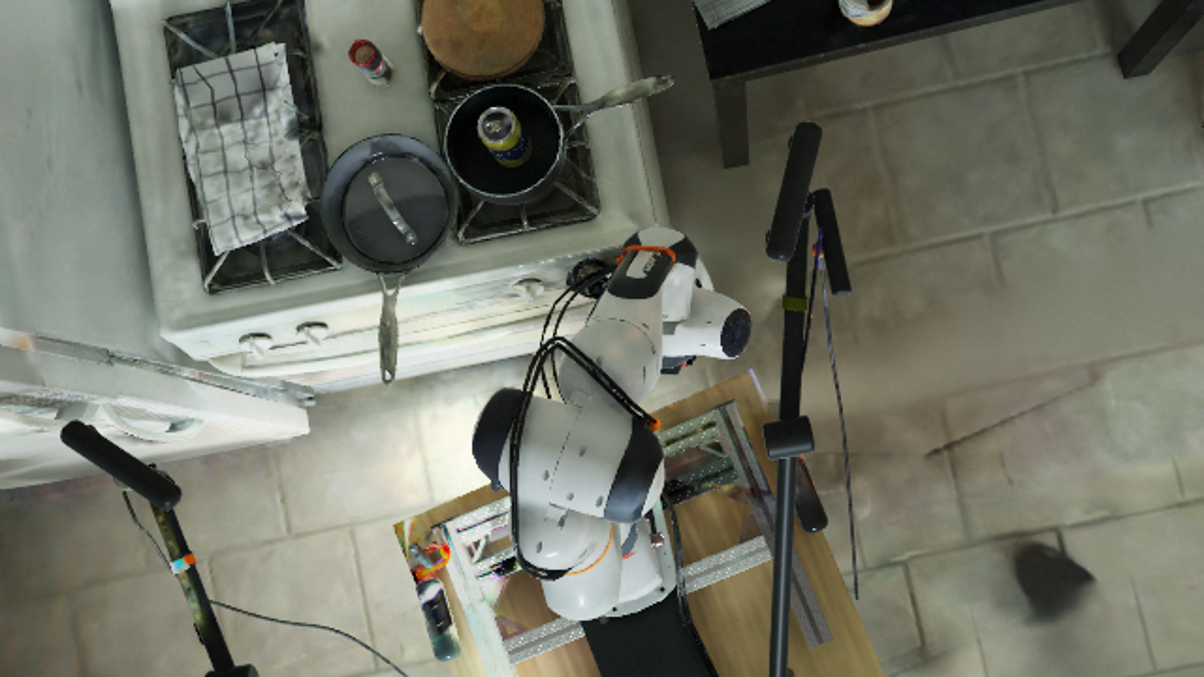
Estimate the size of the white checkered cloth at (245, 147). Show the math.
Real size ≈ 28.6 cm
Edge pixels: (224, 56), (266, 236)
Apparent size = √((266 - 224)² + (236 - 56)²) = 185 px
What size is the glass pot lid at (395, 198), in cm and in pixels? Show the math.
Real size ≈ 16.7 cm
Edge pixels: (395, 154), (395, 265)
Apparent size = 265 - 154 = 111 px
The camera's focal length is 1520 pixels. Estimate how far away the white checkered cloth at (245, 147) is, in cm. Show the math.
Distance = focal length · real size / apparent size = 1520 · 28.6 / 185 = 235.0 cm
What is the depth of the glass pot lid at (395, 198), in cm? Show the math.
Distance = focal length · real size / apparent size = 1520 · 16.7 / 111 = 228.7 cm
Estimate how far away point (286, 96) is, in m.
2.275
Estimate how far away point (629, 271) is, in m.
1.876
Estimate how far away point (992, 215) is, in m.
3.089
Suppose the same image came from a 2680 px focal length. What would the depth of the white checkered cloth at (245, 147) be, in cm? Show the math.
Distance = focal length · real size / apparent size = 2680 · 28.6 / 185 = 414.3 cm
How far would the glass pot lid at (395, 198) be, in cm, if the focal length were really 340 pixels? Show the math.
Distance = focal length · real size / apparent size = 340 · 16.7 / 111 = 51.2 cm
